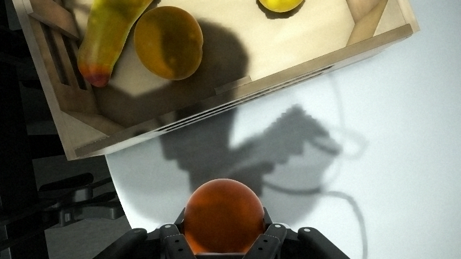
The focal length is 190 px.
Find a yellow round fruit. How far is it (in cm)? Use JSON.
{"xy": [155, 45], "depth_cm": 14.9}
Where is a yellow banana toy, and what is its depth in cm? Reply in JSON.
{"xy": [109, 33], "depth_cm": 17.7}
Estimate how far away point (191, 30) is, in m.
0.155
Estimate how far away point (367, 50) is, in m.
0.150
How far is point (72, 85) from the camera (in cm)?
17.9
